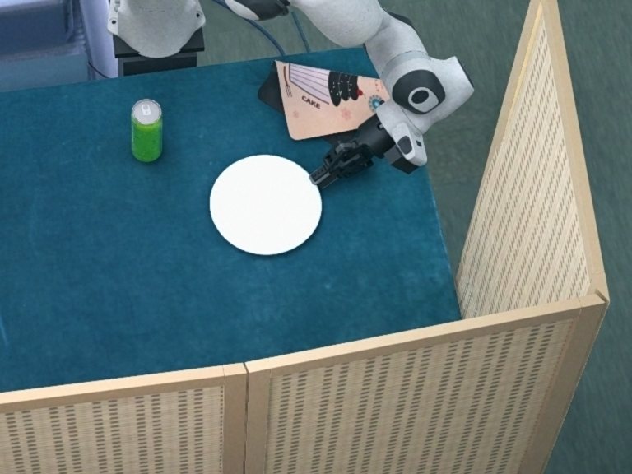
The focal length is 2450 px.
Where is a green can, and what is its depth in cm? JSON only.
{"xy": [144, 143], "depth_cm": 446.4}
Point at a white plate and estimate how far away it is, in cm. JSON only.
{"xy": [270, 208], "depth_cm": 450.8}
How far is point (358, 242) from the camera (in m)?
4.49
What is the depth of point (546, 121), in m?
3.67
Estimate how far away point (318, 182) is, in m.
4.49
